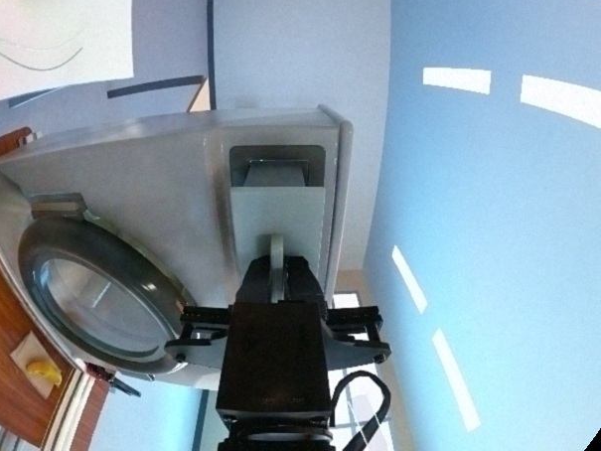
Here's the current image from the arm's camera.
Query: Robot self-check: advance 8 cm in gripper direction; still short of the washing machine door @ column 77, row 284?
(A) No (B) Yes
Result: (A) No
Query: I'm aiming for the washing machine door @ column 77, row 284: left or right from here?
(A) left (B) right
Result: (A) left
